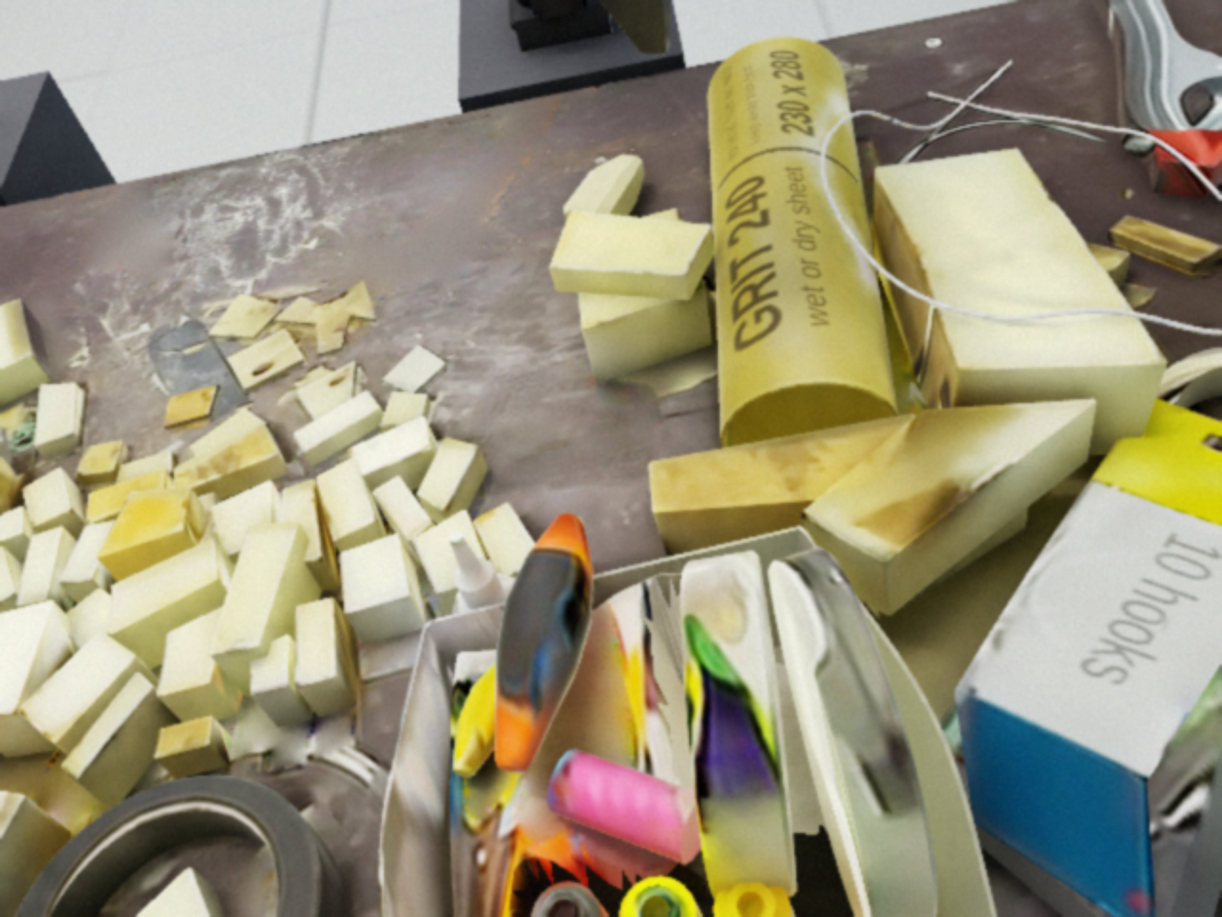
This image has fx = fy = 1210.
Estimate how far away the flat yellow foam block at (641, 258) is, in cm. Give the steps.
Actual span ≈ 7.0 cm
Edges: (555, 250), (708, 265)
Apparent span = √((708 − 555)² + (265 − 250)²) = 154 px
Depth = focal length × actual span ÷ apparent span = 1210 × 7.0 ÷ 154 = 55.0 cm
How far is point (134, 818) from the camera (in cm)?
43.6
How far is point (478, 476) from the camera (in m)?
0.53
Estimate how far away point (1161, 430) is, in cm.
46.2
